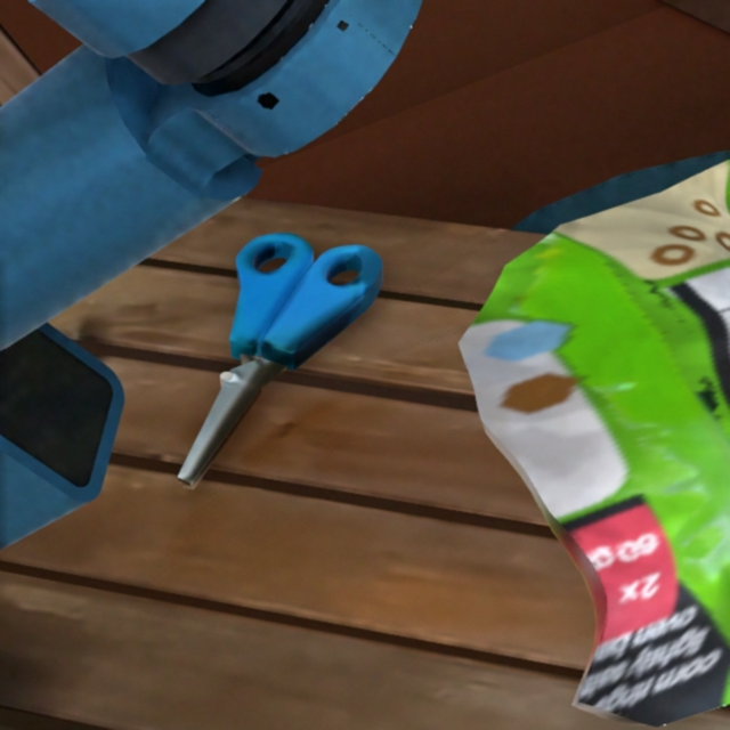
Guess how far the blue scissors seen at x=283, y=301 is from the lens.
72.4cm
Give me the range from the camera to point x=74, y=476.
49.4cm
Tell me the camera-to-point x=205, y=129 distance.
39.4cm
